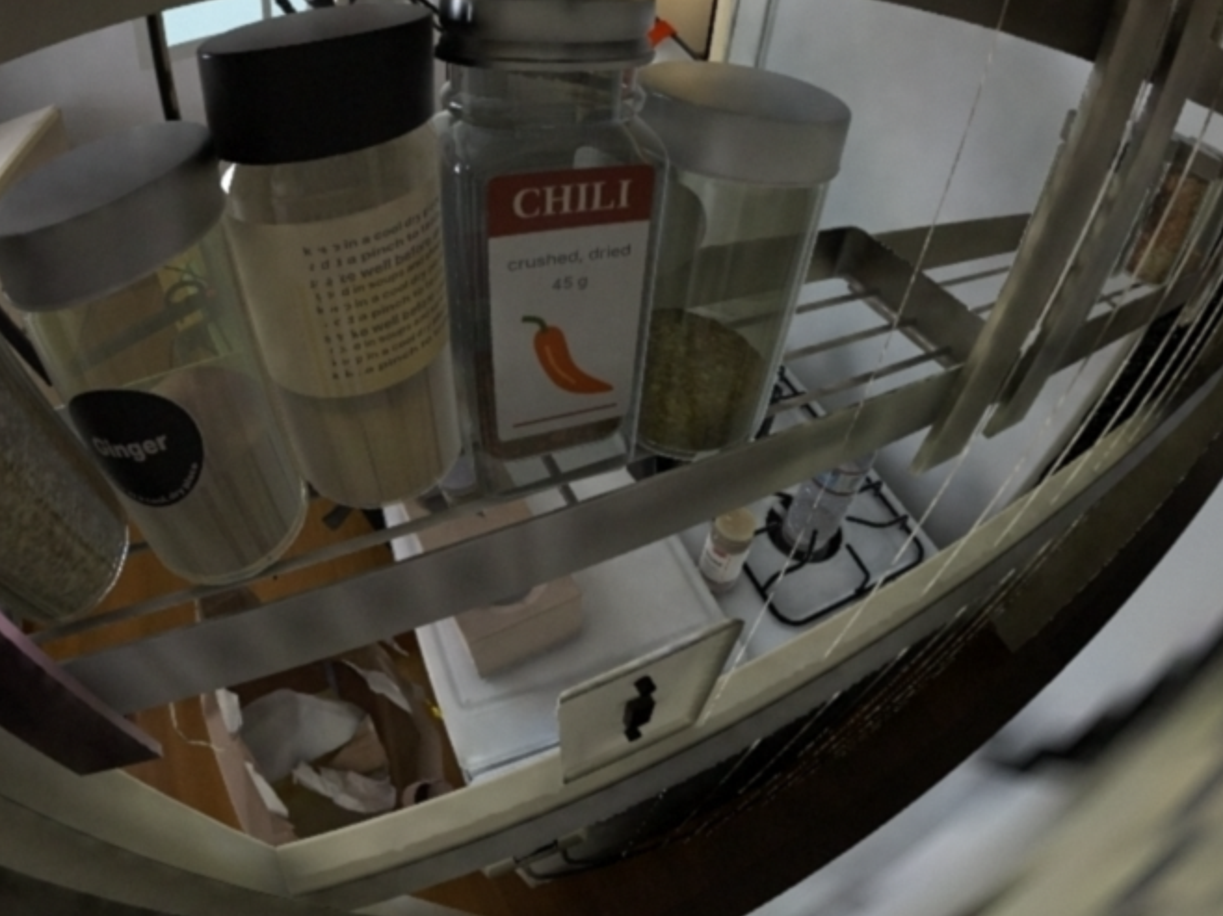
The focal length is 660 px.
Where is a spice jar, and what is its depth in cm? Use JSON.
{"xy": [389, 409], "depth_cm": 12.7}
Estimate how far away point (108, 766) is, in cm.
10.4
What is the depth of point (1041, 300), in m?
0.174
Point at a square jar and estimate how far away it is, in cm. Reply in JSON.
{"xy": [517, 157], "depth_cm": 10.0}
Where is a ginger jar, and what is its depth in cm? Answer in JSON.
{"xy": [147, 394], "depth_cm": 8.5}
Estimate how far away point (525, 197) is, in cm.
10.4
